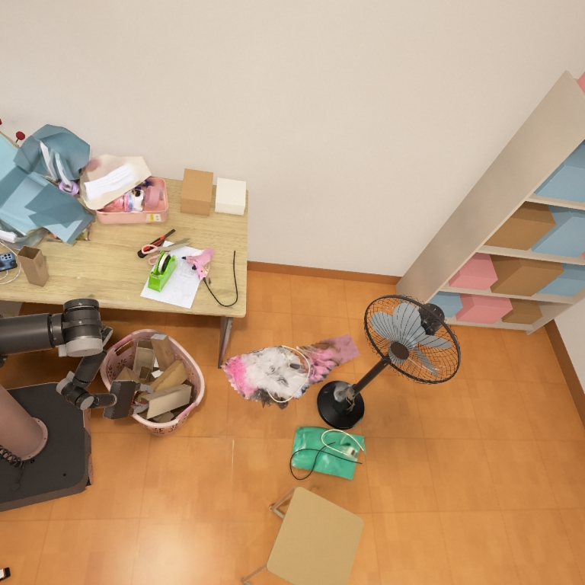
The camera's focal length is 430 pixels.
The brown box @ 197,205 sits 2.10 meters from the camera.
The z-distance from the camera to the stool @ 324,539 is 1.79 meters.
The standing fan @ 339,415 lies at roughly 2.54 meters from the camera.
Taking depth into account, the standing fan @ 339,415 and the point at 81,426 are 1.37 meters apart.
